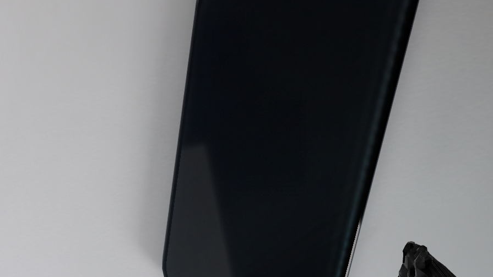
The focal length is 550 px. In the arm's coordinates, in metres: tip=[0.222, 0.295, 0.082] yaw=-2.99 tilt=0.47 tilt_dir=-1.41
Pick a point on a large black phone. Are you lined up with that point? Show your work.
Large black phone: at (280, 207)
Where the gripper would land: (196, 153)
Error right in the picture ~ 0.034 m
Error up in the picture ~ -0.022 m
Picture right, in the arm's axes = (cos(yaw), sin(yaw)) = (cos(-2.99), sin(-2.99)) = (-0.989, -0.151)
Picture up, in the arm's axes = (-sin(yaw), cos(yaw)) = (0.151, -0.989)
Move = error right * picture right + error up * picture up = 0.034 * (-0.989, -0.151) + (-0.022) * (0.151, -0.989) = (-0.037, 0.017) m
Goal = tip + move = (0.222, 0.295) + (-0.037, 0.017) = (0.185, 0.312) m
Length of the move = sqrt((-0.037)**2 + 0.017**2) = 0.041 m
Lined up (within 0.02 m)? 0.041 >= 0.02, so no
